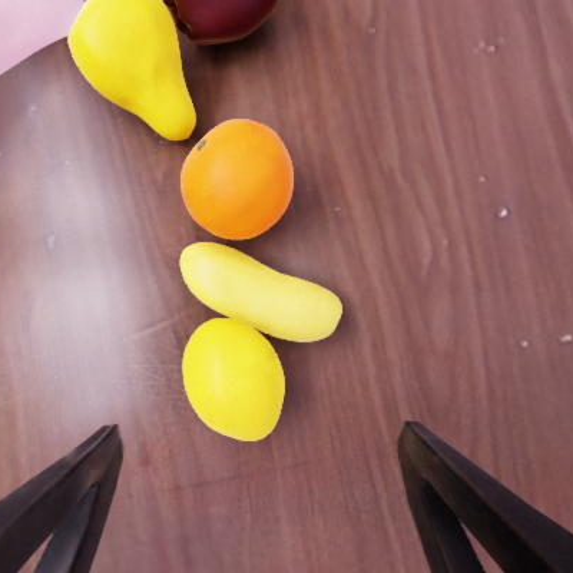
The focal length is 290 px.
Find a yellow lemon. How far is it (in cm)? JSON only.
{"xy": [227, 383], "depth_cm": 15.8}
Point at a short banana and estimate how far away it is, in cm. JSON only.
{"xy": [227, 285], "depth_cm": 18.2}
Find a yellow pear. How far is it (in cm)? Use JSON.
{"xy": [128, 43], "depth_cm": 16.5}
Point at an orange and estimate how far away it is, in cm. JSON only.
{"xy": [254, 169], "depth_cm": 15.2}
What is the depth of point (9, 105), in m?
0.219
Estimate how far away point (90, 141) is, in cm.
22.0
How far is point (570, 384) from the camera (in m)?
0.230
